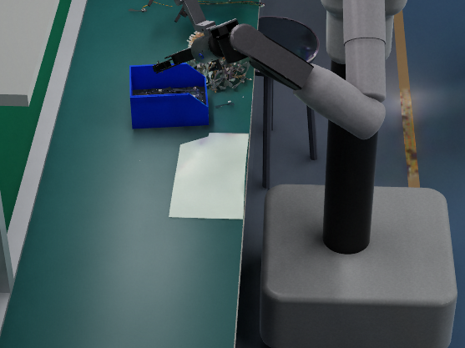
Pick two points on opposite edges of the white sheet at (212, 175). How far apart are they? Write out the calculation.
Physical size ≈ 15.6 cm
Endpoints: (175, 173), (244, 177)
Apparent size = √((244 - 175)² + (177 - 173)²) = 69 px
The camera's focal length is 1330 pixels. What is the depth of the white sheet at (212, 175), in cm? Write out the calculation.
Distance from the camera = focal length × physical size / apparent size = 1330 × 15.6 / 69 = 300.7 cm
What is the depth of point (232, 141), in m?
3.066
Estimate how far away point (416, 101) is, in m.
4.550
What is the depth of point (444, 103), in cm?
453.6
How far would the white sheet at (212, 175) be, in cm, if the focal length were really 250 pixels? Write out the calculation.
Distance from the camera = focal length × physical size / apparent size = 250 × 15.6 / 69 = 56.5 cm
